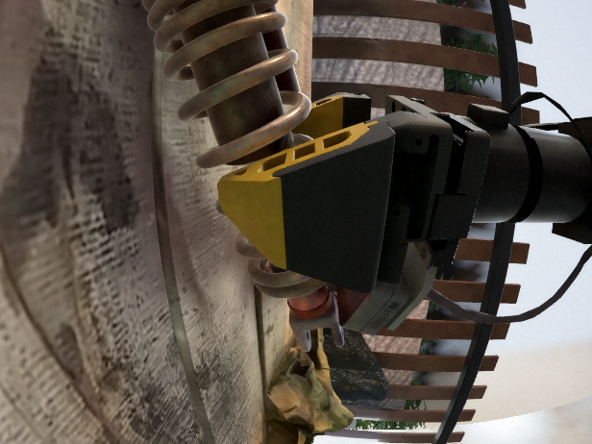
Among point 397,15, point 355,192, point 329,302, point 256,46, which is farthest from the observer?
point 397,15

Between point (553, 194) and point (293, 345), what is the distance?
396 mm

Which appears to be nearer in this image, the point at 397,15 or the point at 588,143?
the point at 588,143

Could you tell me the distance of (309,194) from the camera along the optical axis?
0.09 meters

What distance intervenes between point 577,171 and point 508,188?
5.4 cm

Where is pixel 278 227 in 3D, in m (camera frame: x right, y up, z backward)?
(-0.006, -0.002, -0.097)

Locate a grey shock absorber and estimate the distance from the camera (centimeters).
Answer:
(240, 80), 9.8 centimeters

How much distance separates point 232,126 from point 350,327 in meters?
0.12

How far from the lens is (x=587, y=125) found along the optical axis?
11.7 centimetres

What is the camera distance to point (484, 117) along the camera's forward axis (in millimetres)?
114

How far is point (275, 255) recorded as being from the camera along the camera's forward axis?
0.10m

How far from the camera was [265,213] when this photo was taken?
9.6 cm

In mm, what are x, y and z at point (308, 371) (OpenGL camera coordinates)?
(18, -207, -379)

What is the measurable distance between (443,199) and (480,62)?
576 millimetres

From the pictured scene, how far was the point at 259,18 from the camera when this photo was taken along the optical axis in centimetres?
9.2

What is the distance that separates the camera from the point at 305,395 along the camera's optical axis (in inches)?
14.15

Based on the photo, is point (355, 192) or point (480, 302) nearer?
point (355, 192)

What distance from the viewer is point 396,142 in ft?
0.28
